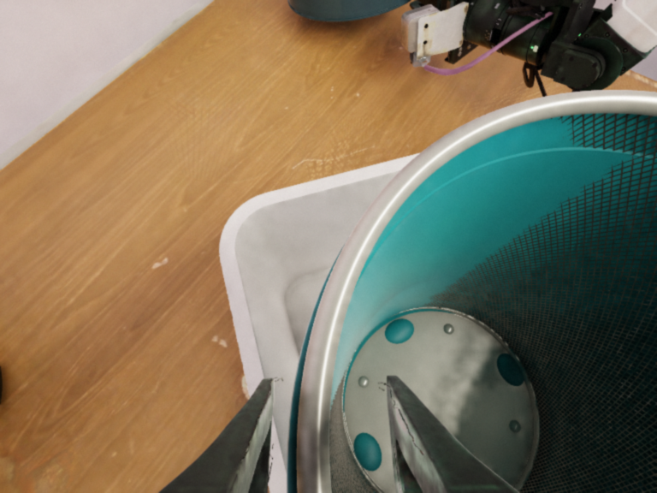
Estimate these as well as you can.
hand-frame displacement to the teal bucket at (490, 196): right 0.083 metres; up 0.024 metres; forward 0.107 metres
fingertip-to-point at (187, 282) lateral offset: left 0.164 metres
claw tip to the point at (635, 348) distance: 0.253 metres
